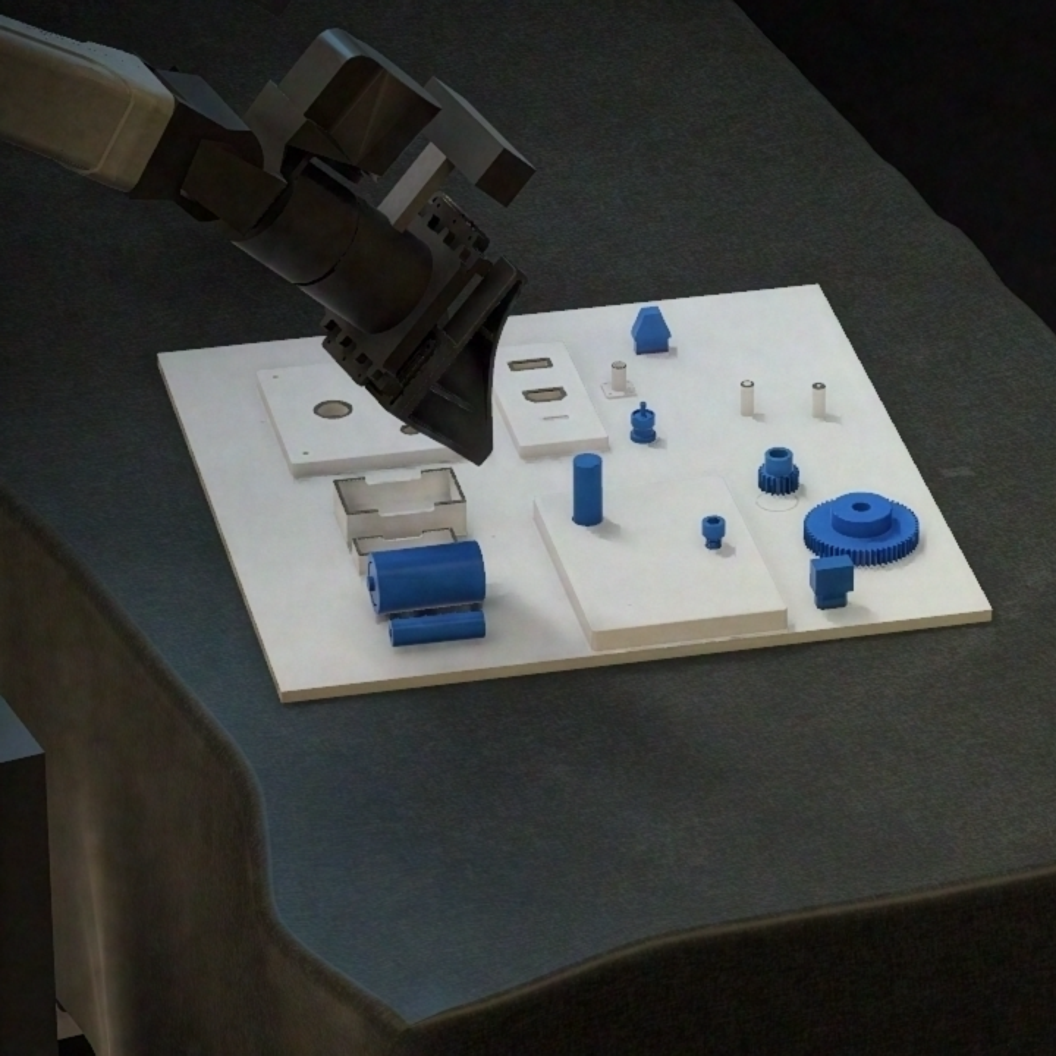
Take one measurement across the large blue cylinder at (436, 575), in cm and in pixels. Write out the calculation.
True size ≈ 6.3 cm
Edges: (366, 584), (485, 570)
Apparent size = √((485 - 366)² + (584 - 570)²) = 120 px
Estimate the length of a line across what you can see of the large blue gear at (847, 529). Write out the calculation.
True size ≈ 6.2 cm
Edges: (803, 529), (919, 529)
Apparent size = 919 - 803 = 116 px
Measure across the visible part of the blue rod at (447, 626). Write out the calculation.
True size ≈ 5.1 cm
Edges: (388, 633), (485, 623)
Apparent size = √((485 - 388)² + (633 - 623)²) = 98 px
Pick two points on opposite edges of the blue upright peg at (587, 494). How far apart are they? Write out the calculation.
True size ≈ 4.0 cm
Edges: (587, 453), (587, 526)
Apparent size = 526 - 453 = 73 px
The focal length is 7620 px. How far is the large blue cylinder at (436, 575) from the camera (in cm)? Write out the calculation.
Distance from the camera = focal length · true size / apparent size = 7620 · 6.3 / 120 = 400.1 cm
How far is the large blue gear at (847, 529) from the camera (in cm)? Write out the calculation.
Distance from the camera = focal length · true size / apparent size = 7620 · 6.2 / 116 = 407.3 cm
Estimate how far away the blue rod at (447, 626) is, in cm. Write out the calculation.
Distance from the camera = focal length · true size / apparent size = 7620 · 5.1 / 98 = 396.6 cm
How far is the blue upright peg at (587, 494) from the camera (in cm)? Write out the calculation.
Distance from the camera = focal length · true size / apparent size = 7620 · 4.0 / 73 = 417.5 cm
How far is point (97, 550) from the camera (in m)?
4.105
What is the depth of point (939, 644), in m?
4.035
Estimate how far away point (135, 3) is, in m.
4.699
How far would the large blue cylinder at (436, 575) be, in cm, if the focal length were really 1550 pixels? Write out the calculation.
Distance from the camera = focal length · true size / apparent size = 1550 · 6.3 / 120 = 81.4 cm
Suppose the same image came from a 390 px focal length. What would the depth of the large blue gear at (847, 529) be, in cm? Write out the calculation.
Distance from the camera = focal length · true size / apparent size = 390 · 6.2 / 116 = 20.8 cm
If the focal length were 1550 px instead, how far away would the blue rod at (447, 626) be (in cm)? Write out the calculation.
Distance from the camera = focal length · true size / apparent size = 1550 · 5.1 / 98 = 80.7 cm
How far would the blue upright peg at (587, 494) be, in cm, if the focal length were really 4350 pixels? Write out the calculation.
Distance from the camera = focal length · true size / apparent size = 4350 · 4.0 / 73 = 238.4 cm
